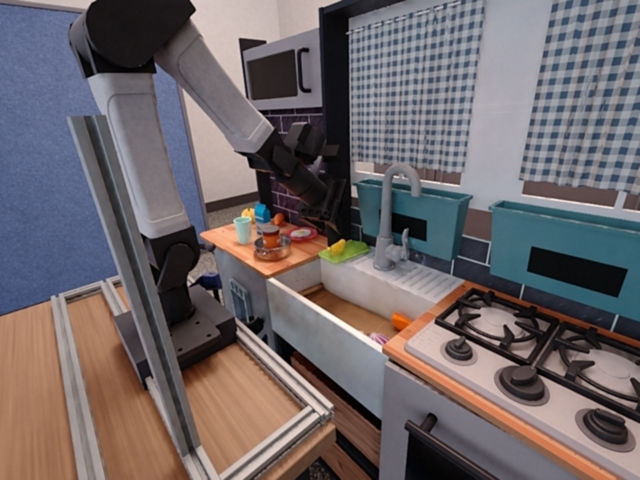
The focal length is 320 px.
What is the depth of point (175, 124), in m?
1.793
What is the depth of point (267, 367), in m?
0.445
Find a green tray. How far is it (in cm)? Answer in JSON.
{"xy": [357, 249], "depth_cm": 79.1}
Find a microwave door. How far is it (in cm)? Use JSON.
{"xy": [289, 72], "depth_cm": 75.6}
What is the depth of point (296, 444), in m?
0.339
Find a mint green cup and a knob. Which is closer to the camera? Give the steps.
Mint green cup: at (245, 237), depth ≈ 86.9 cm
Knob: at (526, 390), depth ≈ 37.1 cm
Depths: 37.1 < 86.9
Answer: knob
